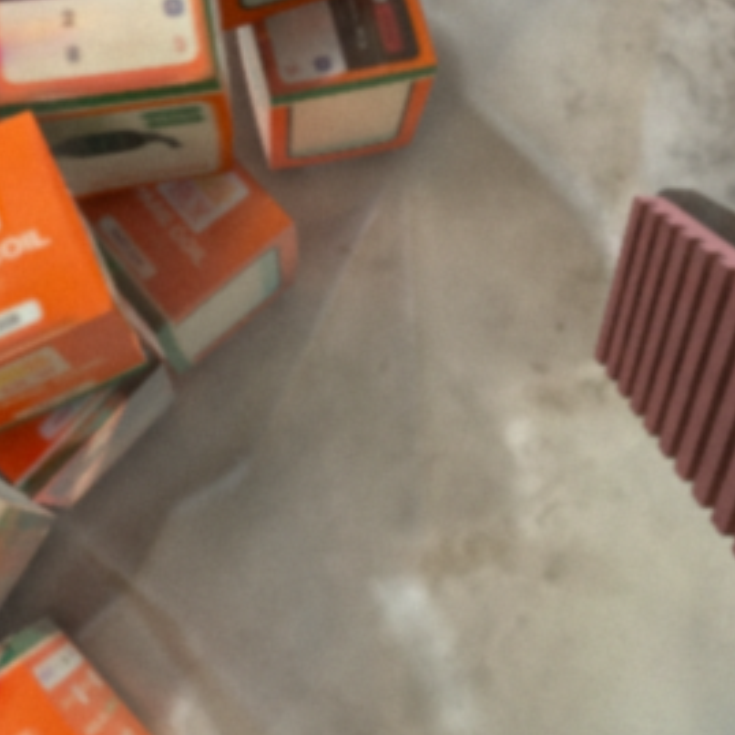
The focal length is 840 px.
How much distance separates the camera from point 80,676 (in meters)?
0.225

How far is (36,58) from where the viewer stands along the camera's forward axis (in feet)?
0.581

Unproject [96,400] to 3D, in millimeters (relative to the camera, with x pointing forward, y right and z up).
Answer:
(211, -70, -9)

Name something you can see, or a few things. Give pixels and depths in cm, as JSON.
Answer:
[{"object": "open orange box", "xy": [6, 719], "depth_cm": 19.0}]

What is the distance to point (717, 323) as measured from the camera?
0.257ft

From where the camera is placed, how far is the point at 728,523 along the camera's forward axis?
0.073 m

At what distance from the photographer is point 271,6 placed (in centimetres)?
23.7

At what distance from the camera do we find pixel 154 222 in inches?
8.75

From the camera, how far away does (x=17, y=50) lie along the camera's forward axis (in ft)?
0.580

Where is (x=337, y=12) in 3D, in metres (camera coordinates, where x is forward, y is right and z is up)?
(0.243, -0.010, 0.099)

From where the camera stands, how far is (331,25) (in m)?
0.242
